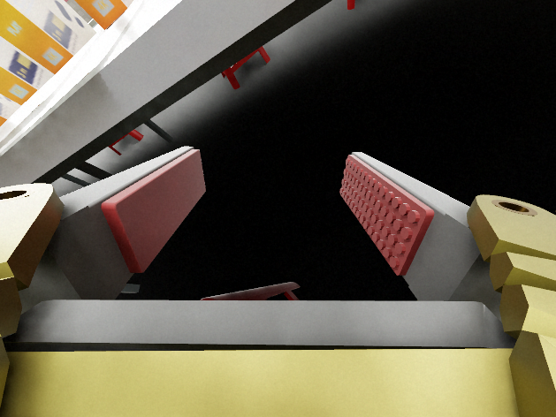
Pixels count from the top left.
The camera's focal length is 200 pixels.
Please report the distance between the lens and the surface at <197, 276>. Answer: It's 98.2cm away.
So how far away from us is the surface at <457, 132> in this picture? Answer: About 72.1cm.
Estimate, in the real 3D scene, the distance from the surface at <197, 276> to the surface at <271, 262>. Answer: 41.5cm
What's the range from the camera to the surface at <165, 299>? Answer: About 101.4cm.
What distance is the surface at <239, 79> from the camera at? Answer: That's 168.0cm.
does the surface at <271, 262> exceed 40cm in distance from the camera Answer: yep
